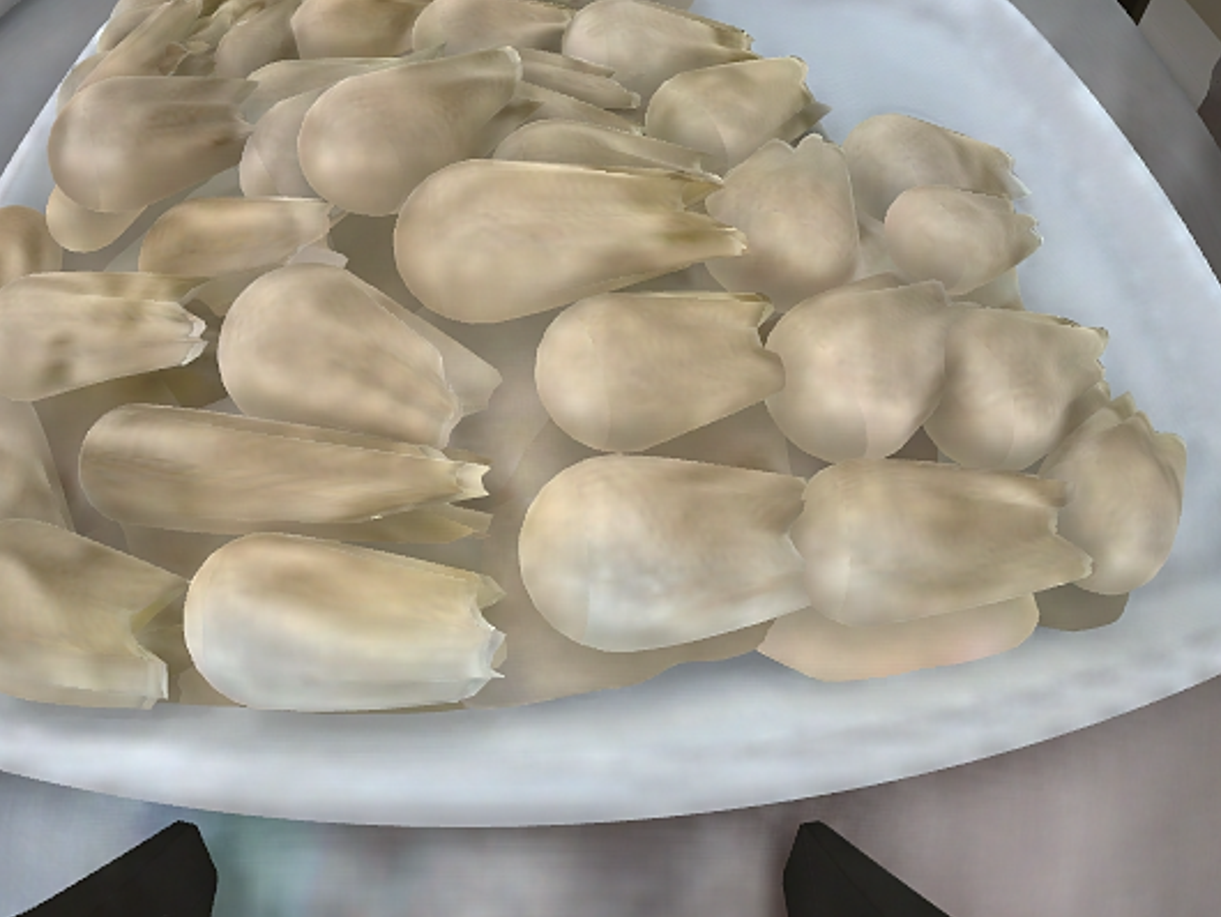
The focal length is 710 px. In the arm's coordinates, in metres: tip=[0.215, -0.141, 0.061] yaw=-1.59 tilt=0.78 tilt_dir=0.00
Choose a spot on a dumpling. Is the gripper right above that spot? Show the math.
Dumpling: at (1111, 480)
Where the gripper would land: (492, 868)
Gap right in the image ≈ 0.096 m
Gap up in the image ≈ 0.048 m
Image right, in the arm's axes = (cos(yaw), sin(yaw)) = (cos(-1.59), sin(-1.59)) = (-0.019, -1.000)
Image up, in the arm's axes = (-sin(yaw), cos(yaw)) = (1.000, -0.019)
Move = gap right × image right + gap up × image up = 0.096 × (-0.019, -1.000) + 0.048 × (1.000, -0.019) = (0.046, -0.097) m
Target = tip + move = (0.215, -0.141) + (0.046, -0.097) = (0.261, -0.238) m
Distance to move = √(0.046² + (-0.097)²) = 0.107 m
Lined up (within 0.02 m)? 0.107 ≥ 0.02, so no
